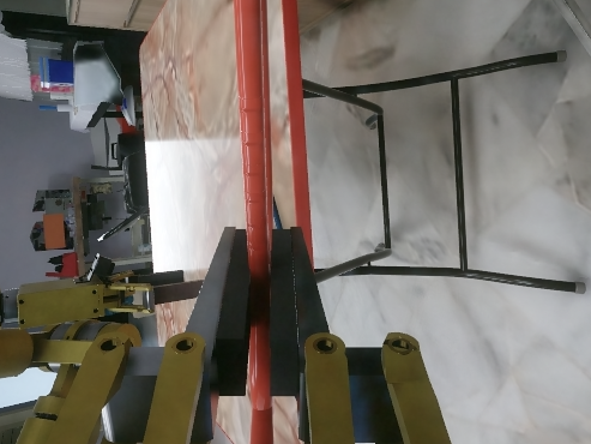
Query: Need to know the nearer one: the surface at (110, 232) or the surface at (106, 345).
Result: The surface at (106, 345)
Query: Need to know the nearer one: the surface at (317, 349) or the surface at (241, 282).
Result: The surface at (317, 349)
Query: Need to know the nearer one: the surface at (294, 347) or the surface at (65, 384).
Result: The surface at (294, 347)
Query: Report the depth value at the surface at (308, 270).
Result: About 6.1 inches
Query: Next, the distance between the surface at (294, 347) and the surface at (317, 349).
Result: About 0.6 inches
